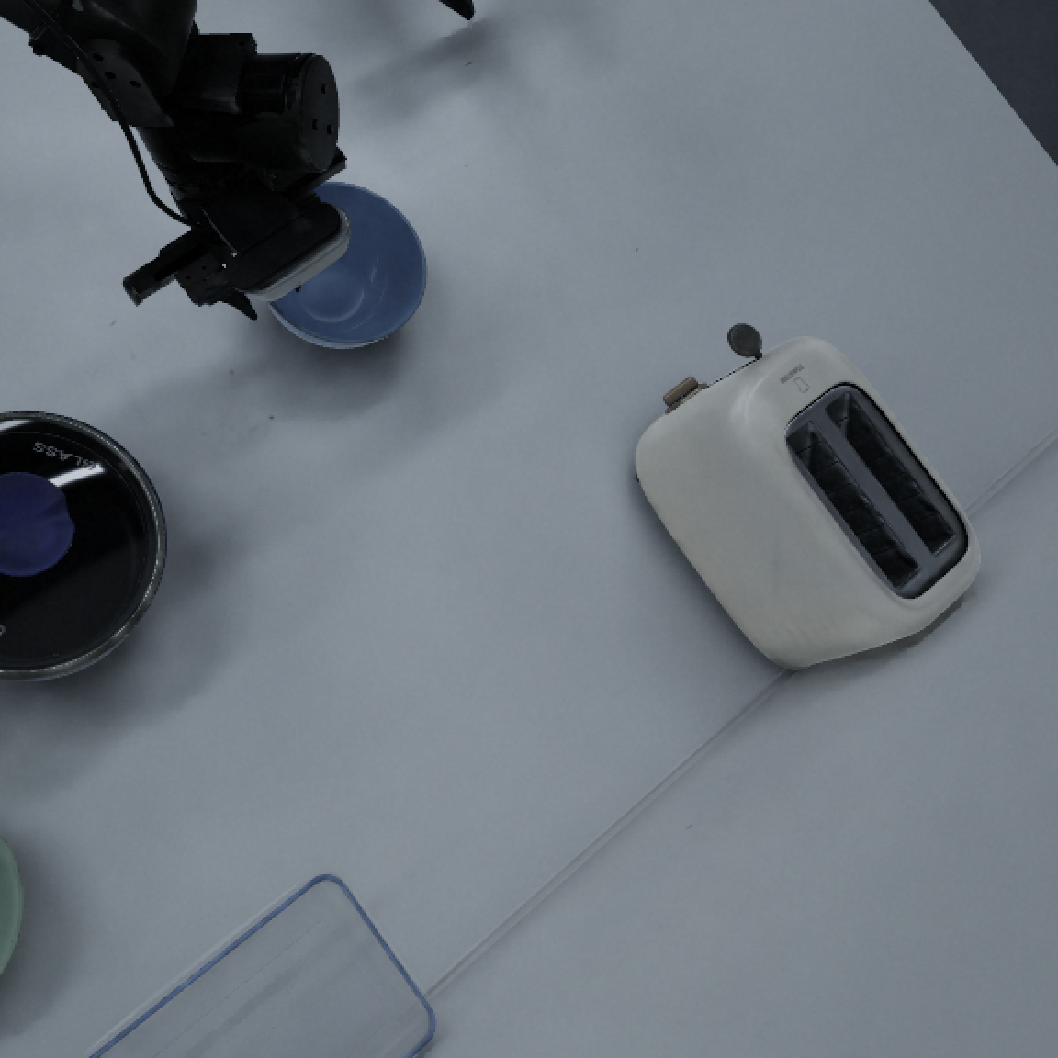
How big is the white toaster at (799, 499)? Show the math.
True size: about 22.1 cm
Endpoints: (712, 383), (903, 637)
Size in pixels = sqrt((903 - 712)^2 + (637 - 383)^2) = 318 px
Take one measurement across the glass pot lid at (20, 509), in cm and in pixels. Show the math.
True size: about 16.9 cm
Endpoints: (20, 413), (20, 679)
Size in pixels = 679 - 413 = 266 px
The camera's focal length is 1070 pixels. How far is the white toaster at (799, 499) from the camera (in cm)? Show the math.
Depth = focal length * true size / size in pixels = 1070 * 22.1 / 318 = 74.4 cm
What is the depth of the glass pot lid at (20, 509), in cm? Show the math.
Depth = focal length * true size / size in pixels = 1070 * 16.9 / 266 = 68.0 cm
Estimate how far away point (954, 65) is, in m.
1.111
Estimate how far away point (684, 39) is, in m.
1.026
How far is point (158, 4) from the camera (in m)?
0.544
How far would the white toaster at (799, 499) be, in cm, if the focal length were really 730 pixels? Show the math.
Depth = focal length * true size / size in pixels = 730 * 22.1 / 318 = 50.7 cm
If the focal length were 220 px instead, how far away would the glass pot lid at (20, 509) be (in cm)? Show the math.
Depth = focal length * true size / size in pixels = 220 * 16.9 / 266 = 14.0 cm
